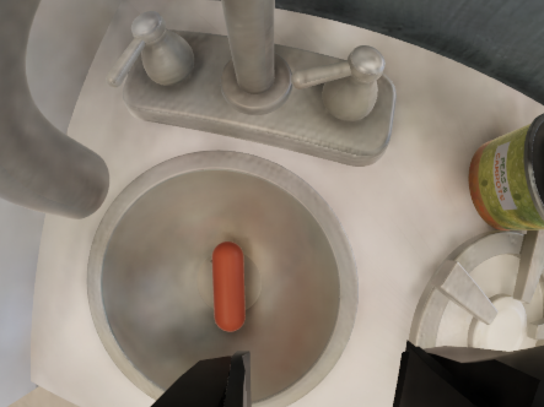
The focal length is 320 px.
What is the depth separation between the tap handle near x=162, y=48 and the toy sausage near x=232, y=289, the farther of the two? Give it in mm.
67mm

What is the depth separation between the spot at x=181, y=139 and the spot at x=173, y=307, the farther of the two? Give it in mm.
39mm

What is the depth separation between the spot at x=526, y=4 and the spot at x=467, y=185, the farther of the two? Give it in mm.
68mm

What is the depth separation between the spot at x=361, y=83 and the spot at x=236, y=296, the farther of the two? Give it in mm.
73mm

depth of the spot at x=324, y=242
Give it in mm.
179mm

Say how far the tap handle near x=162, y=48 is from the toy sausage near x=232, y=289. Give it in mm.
151mm

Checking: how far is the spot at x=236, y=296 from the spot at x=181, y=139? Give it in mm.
106mm

